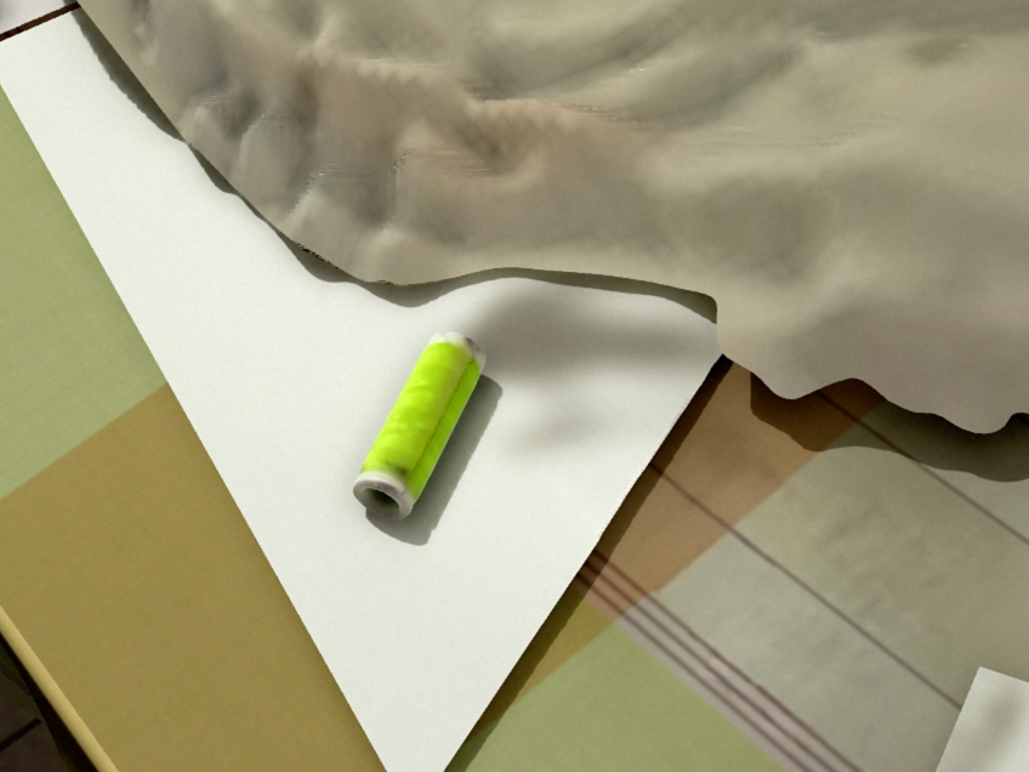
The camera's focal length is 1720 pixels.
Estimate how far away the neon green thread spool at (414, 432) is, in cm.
58.2
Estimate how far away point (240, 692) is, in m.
0.538
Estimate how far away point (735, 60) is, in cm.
62.5
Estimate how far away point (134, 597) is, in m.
0.562
